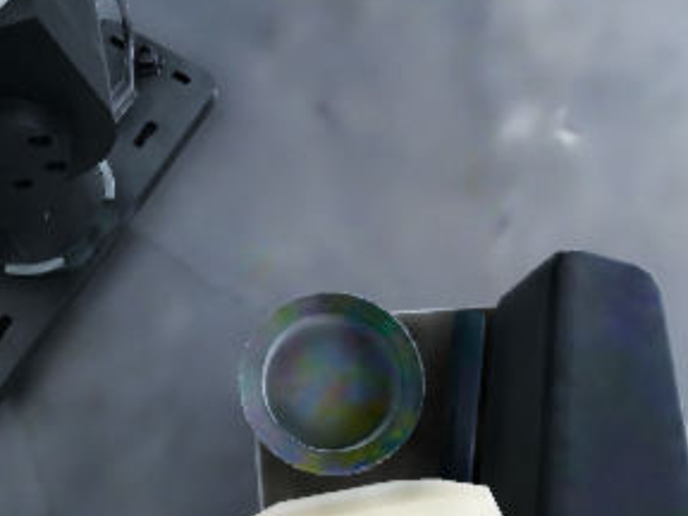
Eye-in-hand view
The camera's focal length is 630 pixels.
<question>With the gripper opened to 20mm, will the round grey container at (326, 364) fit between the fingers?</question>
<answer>No</answer>
